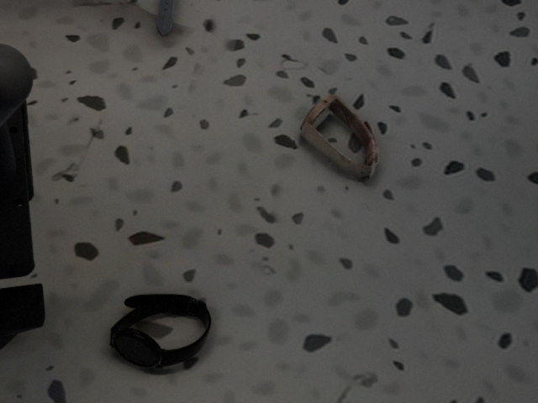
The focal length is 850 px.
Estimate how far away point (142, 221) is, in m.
0.64
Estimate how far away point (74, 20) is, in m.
0.75
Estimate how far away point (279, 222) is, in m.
0.65
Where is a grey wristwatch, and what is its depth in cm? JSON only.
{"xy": [163, 23], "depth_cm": 74.5}
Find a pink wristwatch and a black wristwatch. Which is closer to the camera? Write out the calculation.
Pink wristwatch: pixel (307, 132), depth ≈ 67.4 cm
Black wristwatch: pixel (129, 343), depth ≈ 56.5 cm
Comparison: 56.5 < 67.4
Answer: black wristwatch
